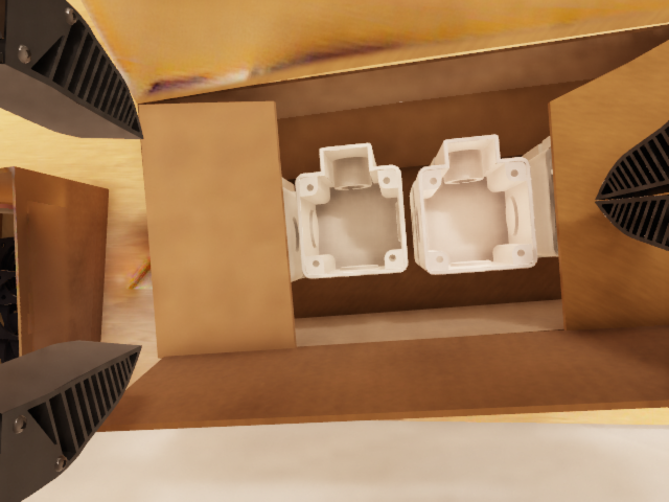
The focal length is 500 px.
From the look of it, the white junction box at column 345, row 229 is 31.2 centimeters from the camera.
From the look of it, the point at column 355, row 396 is 18.9 centimeters from the camera.
From the look of it, the point at column 266, row 146 is 24.9 centimeters from the camera.
